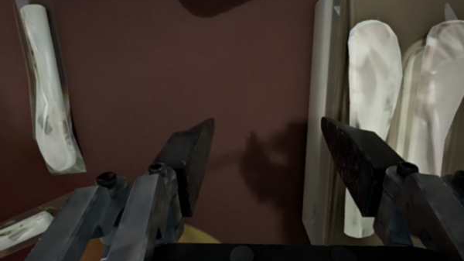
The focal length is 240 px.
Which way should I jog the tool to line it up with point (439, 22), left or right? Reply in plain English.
From the hand's current position, point (439, 22) is to the right.

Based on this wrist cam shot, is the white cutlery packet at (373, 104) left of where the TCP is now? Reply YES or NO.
NO.

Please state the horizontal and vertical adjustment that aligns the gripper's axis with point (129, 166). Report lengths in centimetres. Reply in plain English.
The sideways and vertical offset from the gripper's axis to point (129, 166) is 14 centimetres to the left and 10 centimetres down.

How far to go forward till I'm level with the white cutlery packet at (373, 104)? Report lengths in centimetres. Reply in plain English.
In the pointing direction, the distance still to close between the jaws and the white cutlery packet at (373, 104) is 2 centimetres.

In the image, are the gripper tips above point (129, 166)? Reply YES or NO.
YES.

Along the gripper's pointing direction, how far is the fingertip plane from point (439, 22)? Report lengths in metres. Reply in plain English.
The remaining forward travel before the fingers are even with point (439, 22) is 0.06 metres.

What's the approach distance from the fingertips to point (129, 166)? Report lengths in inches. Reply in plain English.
In the gripper's forward direction, the gap from the tips to point (129, 166) measures 4 inches.

